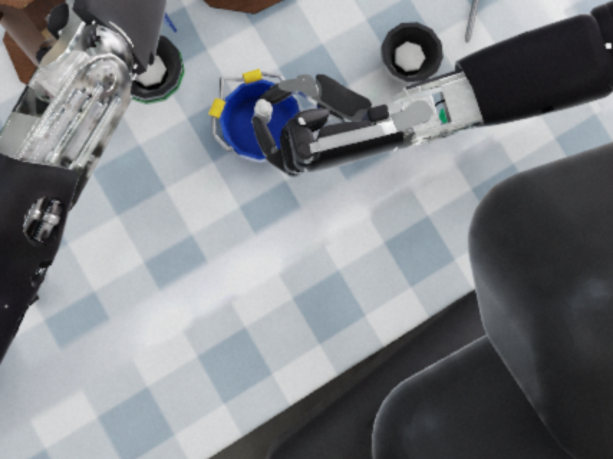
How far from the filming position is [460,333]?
4.890 feet

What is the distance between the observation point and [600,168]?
47.6cm

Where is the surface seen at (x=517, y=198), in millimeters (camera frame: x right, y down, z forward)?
(107, -16, 476)

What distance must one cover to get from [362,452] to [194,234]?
0.62 m

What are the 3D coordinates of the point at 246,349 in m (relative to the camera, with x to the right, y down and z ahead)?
(-0.059, 0.117, 0.973)

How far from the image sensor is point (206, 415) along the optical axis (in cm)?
96.6

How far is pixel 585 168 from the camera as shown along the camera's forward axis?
1.574 feet

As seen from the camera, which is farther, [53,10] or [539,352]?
[53,10]

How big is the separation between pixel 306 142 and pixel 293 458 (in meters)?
0.73

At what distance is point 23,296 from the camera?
0.56 meters

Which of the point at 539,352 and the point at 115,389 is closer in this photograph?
the point at 539,352

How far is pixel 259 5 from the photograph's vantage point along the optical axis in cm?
99.7

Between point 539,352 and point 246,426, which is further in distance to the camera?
point 246,426

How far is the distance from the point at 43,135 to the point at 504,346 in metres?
0.28

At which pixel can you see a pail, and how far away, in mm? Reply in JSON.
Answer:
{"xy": [239, 134], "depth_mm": 988}

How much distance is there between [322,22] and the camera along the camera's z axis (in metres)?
1.01

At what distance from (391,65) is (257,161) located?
0.17 m

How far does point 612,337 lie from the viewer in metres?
0.40
